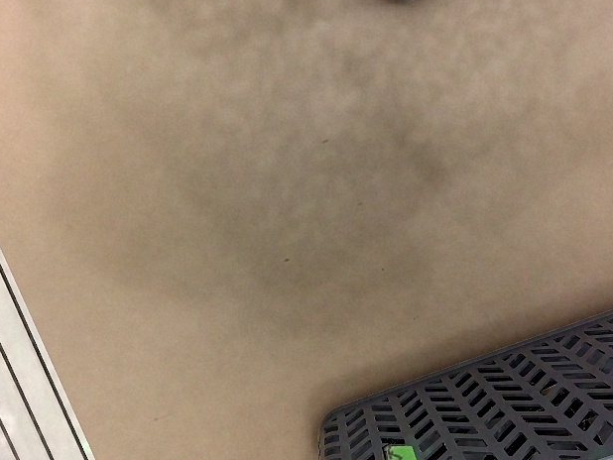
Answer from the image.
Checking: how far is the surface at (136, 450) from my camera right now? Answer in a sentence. It's 13.2 in away.
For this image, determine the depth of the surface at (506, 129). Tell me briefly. Roughly 12.5 in.
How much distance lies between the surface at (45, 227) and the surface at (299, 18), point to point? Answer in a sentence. I'd say 7.8 in.
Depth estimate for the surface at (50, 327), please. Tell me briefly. Estimated at 12.7 in.
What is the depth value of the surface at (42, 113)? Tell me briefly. Roughly 12.0 in.
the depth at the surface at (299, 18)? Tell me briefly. Maybe 11.9 in.
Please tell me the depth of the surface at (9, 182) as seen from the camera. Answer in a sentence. The depth is 12.2 in.
